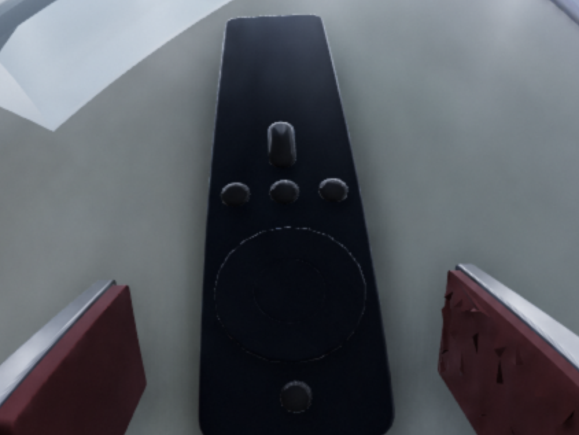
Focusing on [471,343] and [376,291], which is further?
[376,291]

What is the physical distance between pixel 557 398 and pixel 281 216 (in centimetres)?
7.1

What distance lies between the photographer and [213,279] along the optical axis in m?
0.090

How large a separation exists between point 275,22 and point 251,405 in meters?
0.135

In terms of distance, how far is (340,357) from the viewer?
0.080 m

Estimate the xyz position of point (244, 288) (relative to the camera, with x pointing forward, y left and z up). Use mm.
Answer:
(88, 9, -14)

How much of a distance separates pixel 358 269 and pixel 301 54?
8.4cm

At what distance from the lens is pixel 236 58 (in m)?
0.140

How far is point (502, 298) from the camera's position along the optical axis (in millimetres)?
60

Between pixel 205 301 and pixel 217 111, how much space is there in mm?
59

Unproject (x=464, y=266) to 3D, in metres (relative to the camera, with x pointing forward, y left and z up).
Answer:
(0.075, -0.032, -0.008)

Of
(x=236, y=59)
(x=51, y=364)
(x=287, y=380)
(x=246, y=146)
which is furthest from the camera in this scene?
(x=236, y=59)

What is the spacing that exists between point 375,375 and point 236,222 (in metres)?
0.045

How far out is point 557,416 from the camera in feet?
0.127

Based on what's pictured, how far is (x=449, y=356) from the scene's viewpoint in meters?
0.074

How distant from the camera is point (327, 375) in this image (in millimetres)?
78

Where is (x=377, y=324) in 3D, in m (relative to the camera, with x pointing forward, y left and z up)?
(0.084, -0.018, -0.021)

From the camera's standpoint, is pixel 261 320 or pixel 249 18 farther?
pixel 249 18

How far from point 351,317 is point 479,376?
0.096 ft

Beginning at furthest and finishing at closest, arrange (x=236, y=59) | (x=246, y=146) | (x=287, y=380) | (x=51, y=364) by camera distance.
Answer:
(x=236, y=59) > (x=246, y=146) > (x=287, y=380) > (x=51, y=364)

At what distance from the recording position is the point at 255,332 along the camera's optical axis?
82mm

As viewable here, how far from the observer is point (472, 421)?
0.200ft

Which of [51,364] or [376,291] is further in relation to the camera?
[376,291]
